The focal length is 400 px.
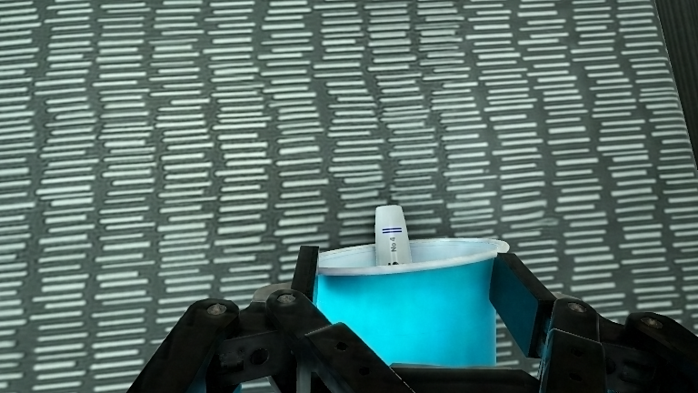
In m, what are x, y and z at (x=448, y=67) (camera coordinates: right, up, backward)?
(0.065, 0.084, -0.265)

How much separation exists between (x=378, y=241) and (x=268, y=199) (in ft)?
0.23

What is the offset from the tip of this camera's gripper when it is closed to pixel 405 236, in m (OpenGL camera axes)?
(0.009, 0.005, -0.057)

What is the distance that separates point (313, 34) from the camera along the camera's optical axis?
0.872 feet

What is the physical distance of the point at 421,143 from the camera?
254 millimetres

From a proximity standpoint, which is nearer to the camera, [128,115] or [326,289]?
[326,289]

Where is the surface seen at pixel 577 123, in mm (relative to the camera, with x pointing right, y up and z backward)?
(148, 47, -261)

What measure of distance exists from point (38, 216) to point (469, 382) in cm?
25.5

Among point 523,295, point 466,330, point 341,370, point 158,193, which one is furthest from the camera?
point 158,193

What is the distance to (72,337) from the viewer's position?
22.3 cm

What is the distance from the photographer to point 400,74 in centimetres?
26.2

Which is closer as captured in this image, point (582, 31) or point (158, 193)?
point (158, 193)

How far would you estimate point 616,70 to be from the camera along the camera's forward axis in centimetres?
27.0

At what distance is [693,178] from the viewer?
259 millimetres

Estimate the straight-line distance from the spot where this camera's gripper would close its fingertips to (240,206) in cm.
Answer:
11.5

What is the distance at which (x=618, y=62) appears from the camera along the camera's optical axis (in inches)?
10.68

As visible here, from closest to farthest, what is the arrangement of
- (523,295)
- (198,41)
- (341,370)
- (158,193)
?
(341,370) < (523,295) < (158,193) < (198,41)

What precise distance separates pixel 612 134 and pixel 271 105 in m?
0.22

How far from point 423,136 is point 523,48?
0.307 feet

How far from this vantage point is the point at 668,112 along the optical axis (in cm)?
26.6

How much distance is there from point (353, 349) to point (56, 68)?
0.27 metres

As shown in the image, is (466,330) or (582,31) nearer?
(466,330)

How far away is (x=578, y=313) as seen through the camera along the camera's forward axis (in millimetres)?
115

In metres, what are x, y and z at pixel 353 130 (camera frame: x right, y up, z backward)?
(0.003, 0.041, -0.254)

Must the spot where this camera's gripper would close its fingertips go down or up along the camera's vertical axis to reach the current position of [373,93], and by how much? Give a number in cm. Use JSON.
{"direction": "up", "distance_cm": 9.4}

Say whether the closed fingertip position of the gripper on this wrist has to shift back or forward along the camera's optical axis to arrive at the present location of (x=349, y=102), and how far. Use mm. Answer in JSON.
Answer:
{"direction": "forward", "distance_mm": 87}
